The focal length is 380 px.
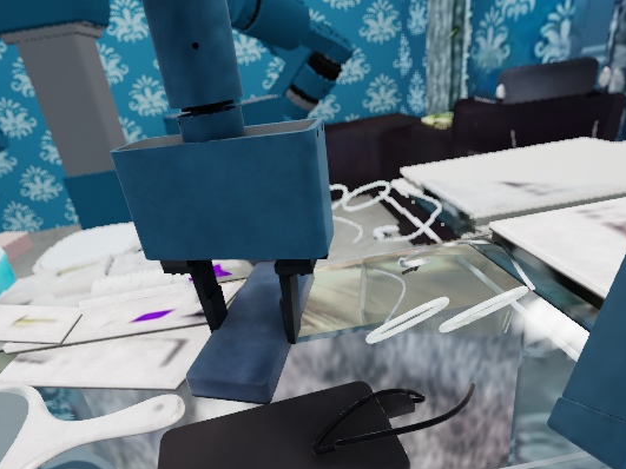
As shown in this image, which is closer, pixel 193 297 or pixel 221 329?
pixel 221 329

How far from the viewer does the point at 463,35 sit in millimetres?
373

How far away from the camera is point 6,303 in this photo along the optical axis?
1.261 feet

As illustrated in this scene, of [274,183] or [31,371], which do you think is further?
[31,371]

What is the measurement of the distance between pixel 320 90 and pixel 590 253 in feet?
0.918

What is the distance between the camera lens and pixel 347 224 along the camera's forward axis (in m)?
0.425

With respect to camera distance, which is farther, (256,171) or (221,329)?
(221,329)

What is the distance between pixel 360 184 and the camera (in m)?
0.410

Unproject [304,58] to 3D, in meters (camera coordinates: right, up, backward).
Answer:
(-0.010, 0.159, -0.352)

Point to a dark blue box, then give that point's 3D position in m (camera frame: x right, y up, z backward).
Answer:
[252,352], at (-0.047, -0.089, -0.284)

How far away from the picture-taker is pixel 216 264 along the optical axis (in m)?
0.414

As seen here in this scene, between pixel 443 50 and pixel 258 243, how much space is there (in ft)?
0.867

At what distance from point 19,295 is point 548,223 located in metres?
0.563

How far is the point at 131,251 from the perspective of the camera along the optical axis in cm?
38.9

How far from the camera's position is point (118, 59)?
0.322 meters

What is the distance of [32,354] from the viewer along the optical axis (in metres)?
0.332

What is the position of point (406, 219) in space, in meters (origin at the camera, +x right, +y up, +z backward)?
(0.100, 0.016, -0.437)

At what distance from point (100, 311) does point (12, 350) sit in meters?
0.081
